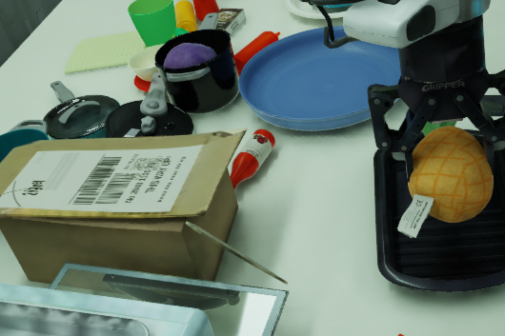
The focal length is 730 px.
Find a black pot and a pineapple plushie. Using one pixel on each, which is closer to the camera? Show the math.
Black pot: pixel (183, 87), depth ≈ 103.6 cm
Pineapple plushie: pixel (439, 168), depth ≈ 70.3 cm
Depths: 70.3 < 103.6
Closer: pineapple plushie
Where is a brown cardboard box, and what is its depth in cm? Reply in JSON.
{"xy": [181, 182], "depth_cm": 75.5}
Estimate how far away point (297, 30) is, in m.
1.22
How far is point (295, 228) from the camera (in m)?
0.84
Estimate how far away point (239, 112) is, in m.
1.06
